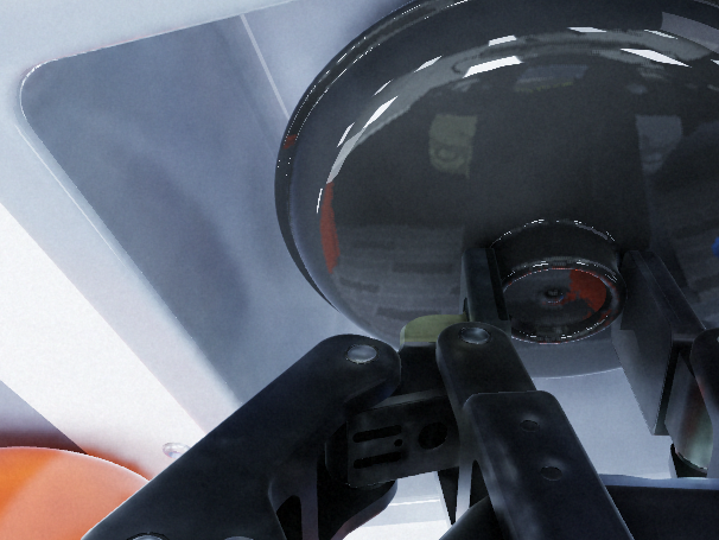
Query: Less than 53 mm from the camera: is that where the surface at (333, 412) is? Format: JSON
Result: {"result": false}
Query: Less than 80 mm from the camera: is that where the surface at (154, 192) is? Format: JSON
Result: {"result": false}
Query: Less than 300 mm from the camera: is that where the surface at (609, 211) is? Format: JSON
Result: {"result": true}
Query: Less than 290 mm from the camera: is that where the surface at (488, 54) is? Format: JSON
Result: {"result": true}
